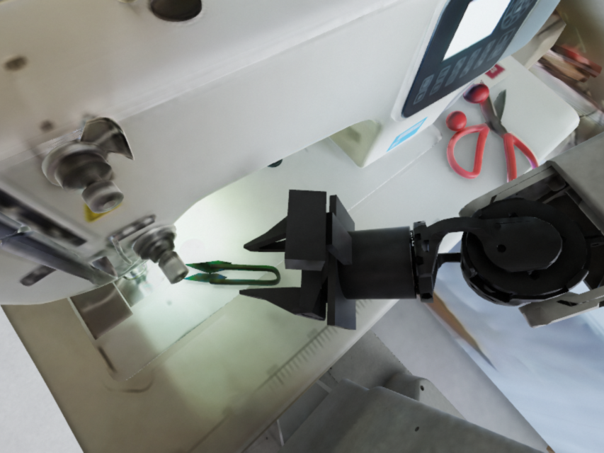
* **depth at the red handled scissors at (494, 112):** 438 mm.
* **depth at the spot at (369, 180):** 375 mm.
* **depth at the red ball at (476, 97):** 430 mm.
